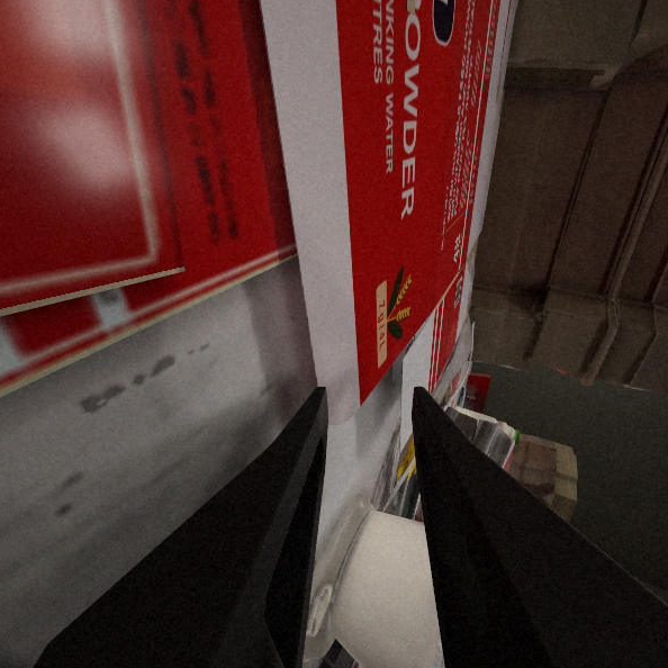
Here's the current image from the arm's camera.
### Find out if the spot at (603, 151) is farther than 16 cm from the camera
Yes.

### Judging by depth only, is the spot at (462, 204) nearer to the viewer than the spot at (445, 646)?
No.

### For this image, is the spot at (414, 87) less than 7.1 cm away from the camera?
No.

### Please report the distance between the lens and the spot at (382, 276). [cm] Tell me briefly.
12.5 cm from the camera.

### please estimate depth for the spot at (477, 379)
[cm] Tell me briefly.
It's roughly 130.0 cm from the lens.

